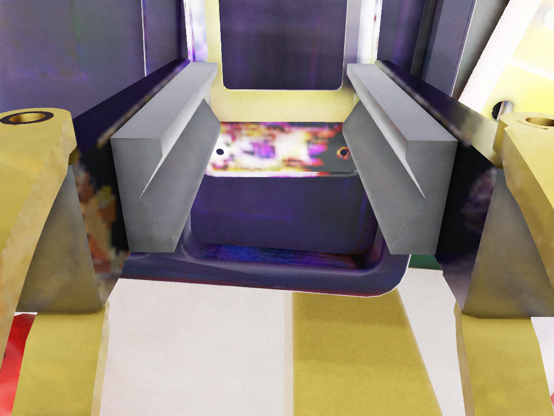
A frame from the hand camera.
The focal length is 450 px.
State the distance between the gripper fingertips and the backing sheet at (x=504, y=51). (in centimeters)
15.1
